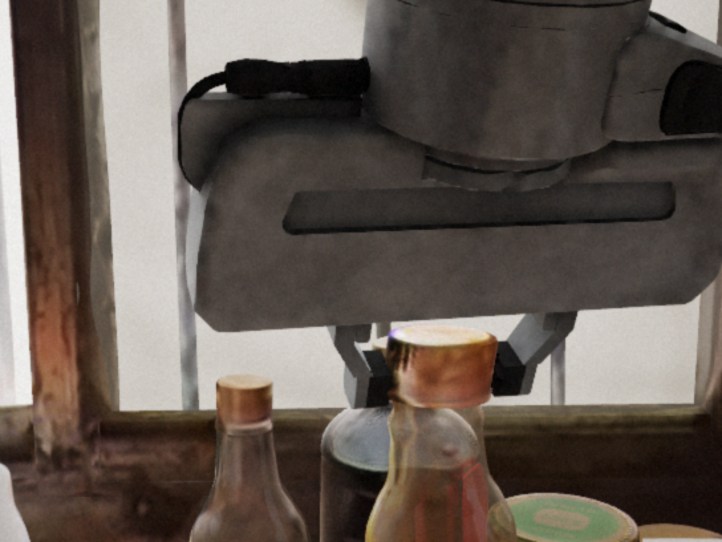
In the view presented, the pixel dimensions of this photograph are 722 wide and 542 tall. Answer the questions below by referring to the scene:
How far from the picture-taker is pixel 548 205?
1.074ft

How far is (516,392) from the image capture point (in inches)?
14.89

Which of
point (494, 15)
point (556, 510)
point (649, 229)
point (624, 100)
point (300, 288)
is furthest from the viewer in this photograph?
point (556, 510)

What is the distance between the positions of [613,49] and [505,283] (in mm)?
94

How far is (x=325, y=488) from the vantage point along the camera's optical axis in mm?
521

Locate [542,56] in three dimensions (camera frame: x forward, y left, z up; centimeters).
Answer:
(26.6, -5.1, 6.0)

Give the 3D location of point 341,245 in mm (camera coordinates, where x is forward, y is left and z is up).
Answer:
(311, 6, 9)

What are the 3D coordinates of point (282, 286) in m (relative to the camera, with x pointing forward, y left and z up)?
(0.313, 0.027, -0.005)

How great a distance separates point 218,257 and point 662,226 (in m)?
0.16

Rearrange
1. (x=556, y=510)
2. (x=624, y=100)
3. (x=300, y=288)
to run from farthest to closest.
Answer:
1. (x=556, y=510)
2. (x=300, y=288)
3. (x=624, y=100)

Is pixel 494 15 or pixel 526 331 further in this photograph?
pixel 526 331

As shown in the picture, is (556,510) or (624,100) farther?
(556,510)

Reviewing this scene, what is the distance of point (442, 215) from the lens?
31.8 centimetres

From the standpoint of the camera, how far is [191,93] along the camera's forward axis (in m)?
0.29

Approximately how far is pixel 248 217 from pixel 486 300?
9.5 centimetres

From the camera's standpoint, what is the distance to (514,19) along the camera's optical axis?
10.26 inches

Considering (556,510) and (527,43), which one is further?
(556,510)

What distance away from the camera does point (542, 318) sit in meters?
0.36

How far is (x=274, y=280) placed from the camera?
31.1 centimetres

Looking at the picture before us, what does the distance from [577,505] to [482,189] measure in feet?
1.06

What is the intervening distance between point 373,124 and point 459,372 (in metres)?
0.11

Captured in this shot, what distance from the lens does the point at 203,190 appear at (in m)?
0.30

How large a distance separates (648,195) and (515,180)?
0.209ft
